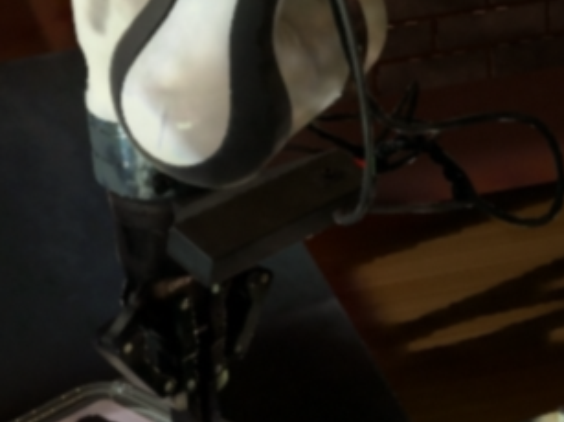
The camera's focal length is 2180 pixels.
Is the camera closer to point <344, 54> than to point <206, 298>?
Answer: Yes.
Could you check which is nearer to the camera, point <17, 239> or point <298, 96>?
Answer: Point <298, 96>.
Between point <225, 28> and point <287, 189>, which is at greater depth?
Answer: Point <287, 189>.
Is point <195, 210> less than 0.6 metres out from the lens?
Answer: No.
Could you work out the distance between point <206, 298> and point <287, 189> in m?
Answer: Approximately 0.11 metres.
